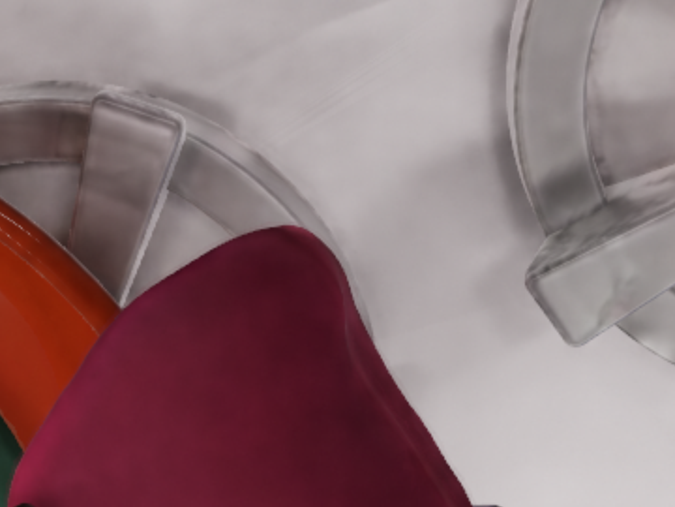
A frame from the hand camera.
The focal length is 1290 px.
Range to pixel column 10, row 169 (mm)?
It's about 260 millimetres away.
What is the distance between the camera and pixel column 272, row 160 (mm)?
Somewhere near 260 millimetres.
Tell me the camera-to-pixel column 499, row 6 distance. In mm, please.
Roughly 246 millimetres from the viewpoint.
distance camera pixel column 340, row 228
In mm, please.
About 265 millimetres from the camera.
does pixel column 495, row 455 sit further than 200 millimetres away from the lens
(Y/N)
Y
